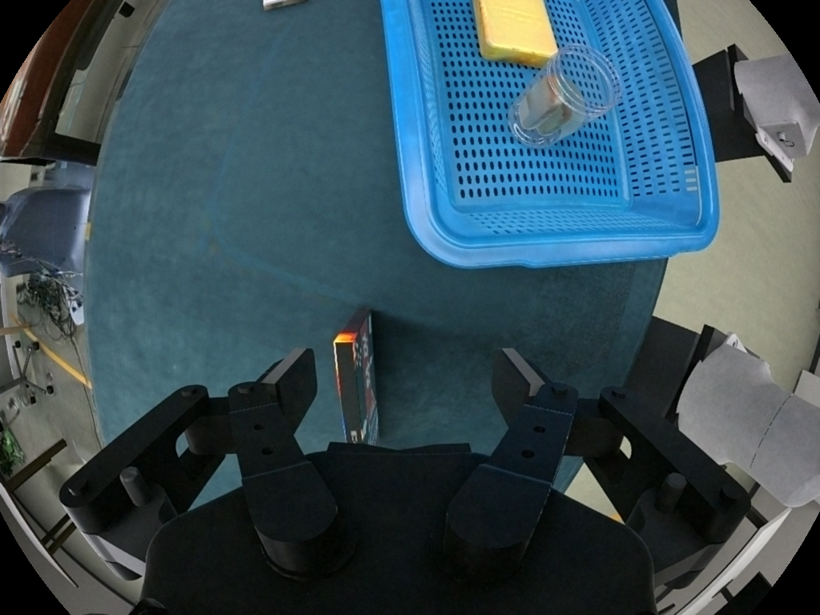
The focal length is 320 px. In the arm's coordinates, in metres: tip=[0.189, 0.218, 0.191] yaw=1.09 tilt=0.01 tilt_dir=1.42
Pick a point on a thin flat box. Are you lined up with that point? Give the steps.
Thin flat box: pixel (350, 360)
Where the gripper would land: (405, 300)
Gap right in the picture: about -0.034 m
Gap up in the picture: about -0.019 m
Picture right, in the arm's axes = (cos(yaw), sin(yaw)) = (cos(1.09), sin(1.09)) = (0.462, 0.887)
Picture up, in the arm's axes = (-sin(yaw), cos(yaw)) = (-0.887, 0.462)
Move = gap right * picture right + gap up * picture up = -0.034 * (0.462, 0.887) + (-0.019) * (-0.887, 0.462) = (0.001, -0.039) m
Goal = tip + move = (0.189, 0.218) + (0.001, -0.039) = (0.190, 0.179) m
Length of the move = sqrt(0.001^2 + (-0.039)^2) = 0.039 m
Lined up (within 0.02 m)? 0.039 >= 0.02, so no
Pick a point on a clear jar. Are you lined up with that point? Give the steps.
Clear jar: pixel (576, 78)
Where the gripper would land: (405, 300)
Gap right in the picture: about 0.132 m
Gap up in the picture: about 0.188 m
Picture right, in the arm's axes = (cos(yaw), sin(yaw)) = (cos(1.09), sin(1.09)) = (0.462, 0.887)
Picture up, in the arm's axes = (-sin(yaw), cos(yaw)) = (-0.887, 0.462)
Move = gap right * picture right + gap up * picture up = 0.132 * (0.462, 0.887) + 0.188 * (-0.887, 0.462) = (-0.106, 0.204) m
Goal = tip + move = (0.189, 0.218) + (-0.106, 0.204) = (0.083, 0.422) m
Length of the move = sqrt((-0.106)^2 + 0.204^2) = 0.230 m
Lined up (within 0.02 m)? 0.230 >= 0.02, so no
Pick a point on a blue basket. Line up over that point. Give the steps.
Blue basket: pixel (598, 241)
Where the gripper would land: (405, 300)
Gap right in the picture: about 0.122 m
Gap up in the picture: about 0.057 m
Picture right, in the arm's axes = (cos(yaw), sin(yaw)) = (cos(1.09), sin(1.09)) = (0.462, 0.887)
Picture up, in the arm's axes = (-sin(yaw), cos(yaw)) = (-0.887, 0.462)
Move = gap right * picture right + gap up * picture up = 0.122 * (0.462, 0.887) + 0.057 * (-0.887, 0.462) = (0.006, 0.135) m
Goal = tip + move = (0.189, 0.218) + (0.006, 0.135) = (0.195, 0.353) m
Length of the move = sqrt(0.006^2 + 0.135^2) = 0.135 m
Lined up before the move (within 0.02 m)? 0.135 >= 0.02, so no
